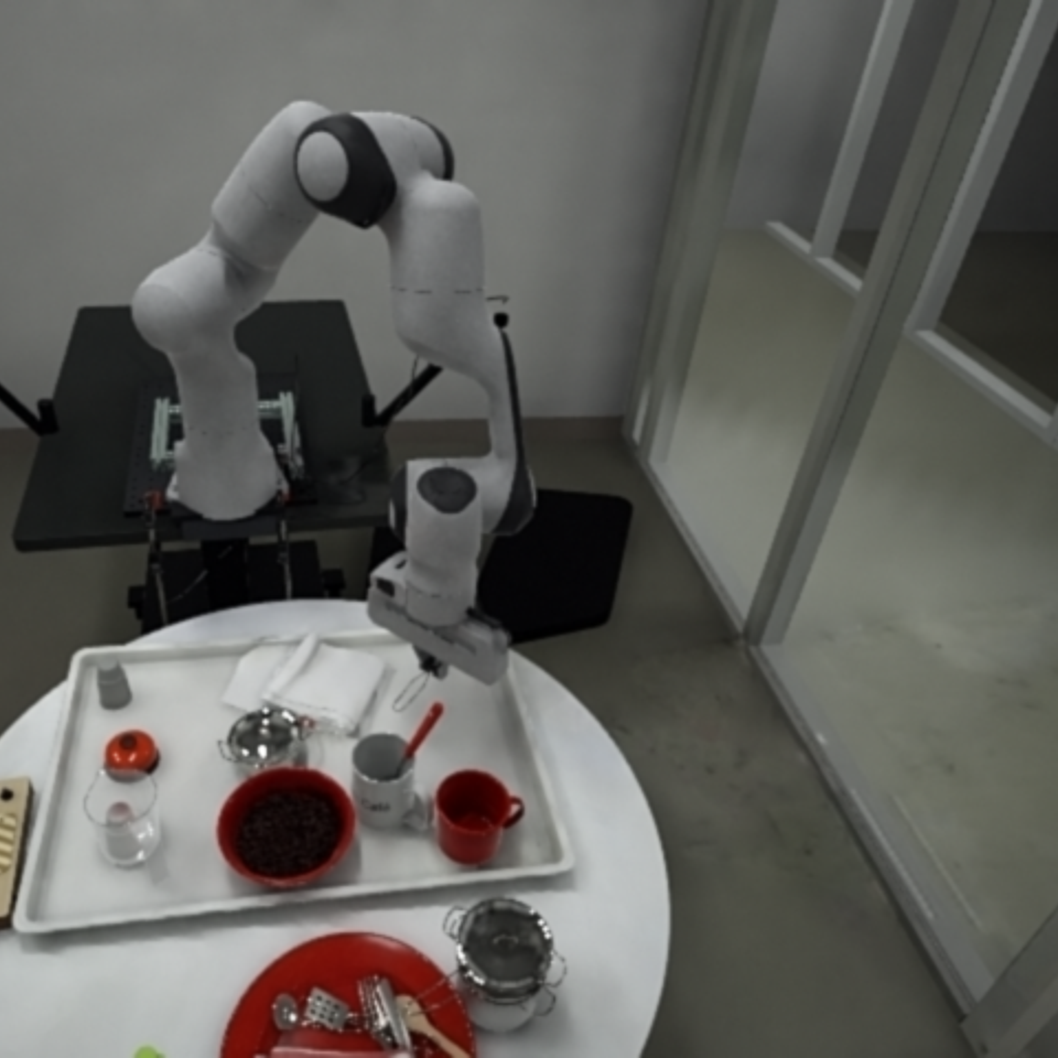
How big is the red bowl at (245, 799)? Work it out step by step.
Real span ~ 16.5 cm
Opposite edges: (216, 826), (354, 826)
Span in the image = 354 - 216 = 138 px
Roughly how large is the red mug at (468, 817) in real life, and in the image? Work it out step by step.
Real span ~ 11.0 cm
Opposite edges: (443, 852), (497, 778)
Span in the image = sqrt((497 - 443)**2 + (852 - 778)**2) = 92 px
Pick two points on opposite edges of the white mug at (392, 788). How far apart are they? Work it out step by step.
Real span ~ 11.5 cm
Opposite edges: (392, 734), (392, 828)
Span in the image = 828 - 734 = 94 px
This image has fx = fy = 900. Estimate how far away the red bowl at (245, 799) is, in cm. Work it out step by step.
Depth = focal length * real span / span in the image = 900 * 16.5 / 138 = 107.6 cm
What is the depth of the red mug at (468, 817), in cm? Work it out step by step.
Depth = focal length * real span / span in the image = 900 * 11.0 / 92 = 107.6 cm
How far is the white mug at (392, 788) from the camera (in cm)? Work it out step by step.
Depth = focal length * real span / span in the image = 900 * 11.5 / 94 = 110.1 cm
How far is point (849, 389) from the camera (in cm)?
202.2
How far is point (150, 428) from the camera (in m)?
1.614
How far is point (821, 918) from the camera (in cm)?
187.4
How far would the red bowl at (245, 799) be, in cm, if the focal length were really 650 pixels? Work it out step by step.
Depth = focal length * real span / span in the image = 650 * 16.5 / 138 = 77.7 cm
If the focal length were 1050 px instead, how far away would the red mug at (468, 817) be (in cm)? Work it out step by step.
Depth = focal length * real span / span in the image = 1050 * 11.0 / 92 = 125.5 cm
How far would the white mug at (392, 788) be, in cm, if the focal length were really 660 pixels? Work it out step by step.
Depth = focal length * real span / span in the image = 660 * 11.5 / 94 = 80.7 cm
